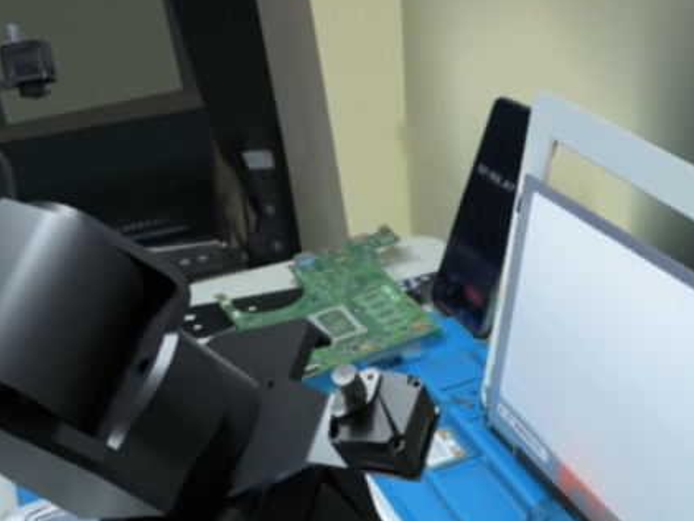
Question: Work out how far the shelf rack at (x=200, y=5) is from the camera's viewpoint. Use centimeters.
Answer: 145.8 cm

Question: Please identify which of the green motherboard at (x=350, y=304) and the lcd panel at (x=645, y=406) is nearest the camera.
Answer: the lcd panel

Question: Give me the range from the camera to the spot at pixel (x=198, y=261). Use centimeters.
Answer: 157.7 cm

